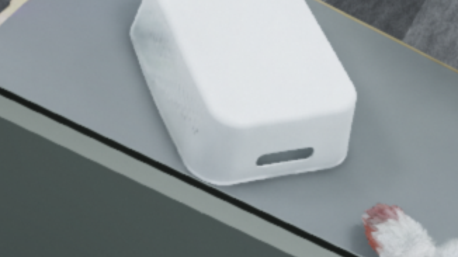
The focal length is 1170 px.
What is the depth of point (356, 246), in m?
1.291
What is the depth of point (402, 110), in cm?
147.4
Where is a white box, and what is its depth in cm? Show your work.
Location: (221, 73)
Opposite edges: (159, 112), (321, 31)
Size in pixels = √((321 − 159)² + (112 − 31)²) = 181 px
True size ≈ 21.3 cm
Depth = focal length × true size ÷ size in pixels = 1170 × 21.3 ÷ 181 = 137.7 cm
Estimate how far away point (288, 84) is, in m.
1.315
